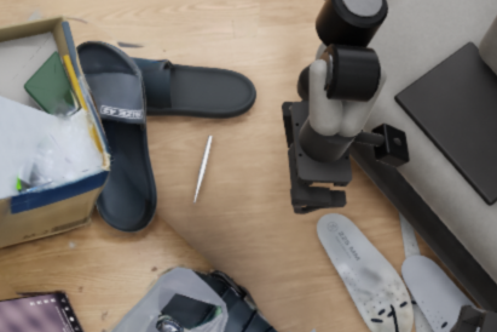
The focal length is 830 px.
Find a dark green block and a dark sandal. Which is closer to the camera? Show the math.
Dark green block: pixel (56, 96), depth ≈ 111.1 cm
Dark sandal: pixel (229, 96), depth ≈ 130.8 cm
Depths: 111.1 < 130.8
Answer: dark green block
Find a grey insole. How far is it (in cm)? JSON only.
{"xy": [363, 269], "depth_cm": 125.8}
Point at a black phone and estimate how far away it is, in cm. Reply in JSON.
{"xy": [51, 319], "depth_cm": 115.7}
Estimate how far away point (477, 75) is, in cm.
116.1
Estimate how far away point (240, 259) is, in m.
1.253
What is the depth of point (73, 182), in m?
1.043
